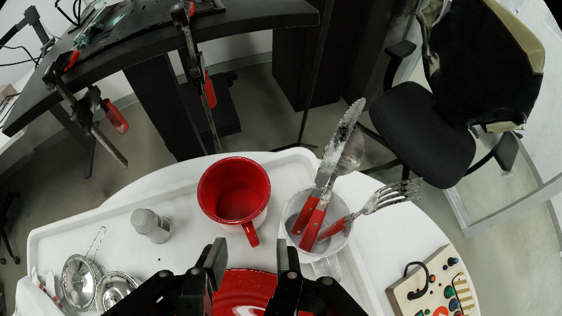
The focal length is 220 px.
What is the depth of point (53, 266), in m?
0.256
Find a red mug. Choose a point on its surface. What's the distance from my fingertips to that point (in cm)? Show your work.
Where the fingertips would meet: at (251, 248), depth ≈ 15.5 cm
Red mug: at (242, 208), depth ≈ 33.1 cm
Forward = object depth - fingertip depth = 33.1 - 15.5 = 17.6 cm
Right of the fingertips ≈ -3.2 cm
Down from the fingertips ≈ -0.3 cm
Total distance = sqrt(forward^2 + right^2 + down^2) = sqrt(17.6^2 + (-3.2)^2 + (-0.3)^2) = 17.9 cm
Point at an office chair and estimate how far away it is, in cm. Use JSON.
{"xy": [489, 87], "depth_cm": 55.7}
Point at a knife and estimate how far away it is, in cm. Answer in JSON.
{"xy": [332, 158], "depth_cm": 21.3}
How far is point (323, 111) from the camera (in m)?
1.404
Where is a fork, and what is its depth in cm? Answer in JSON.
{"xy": [371, 202], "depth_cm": 18.5}
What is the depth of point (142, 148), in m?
1.249
